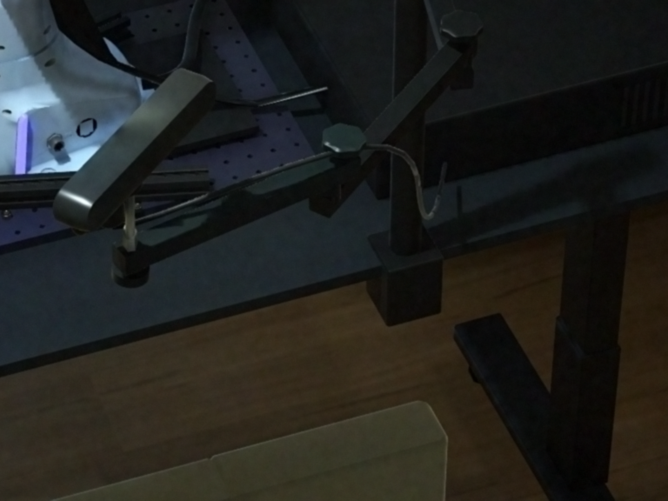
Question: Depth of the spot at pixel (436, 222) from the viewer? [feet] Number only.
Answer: 9.7

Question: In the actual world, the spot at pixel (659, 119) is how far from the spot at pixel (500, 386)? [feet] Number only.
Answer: 2.7

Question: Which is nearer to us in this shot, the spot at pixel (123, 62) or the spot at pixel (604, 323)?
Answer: spot at pixel (123, 62)

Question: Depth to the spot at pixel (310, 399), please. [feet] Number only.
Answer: 12.8

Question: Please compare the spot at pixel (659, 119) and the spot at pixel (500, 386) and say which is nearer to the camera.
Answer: spot at pixel (659, 119)

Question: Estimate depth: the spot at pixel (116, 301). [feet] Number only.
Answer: 9.4

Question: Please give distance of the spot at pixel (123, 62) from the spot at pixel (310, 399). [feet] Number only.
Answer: 3.3

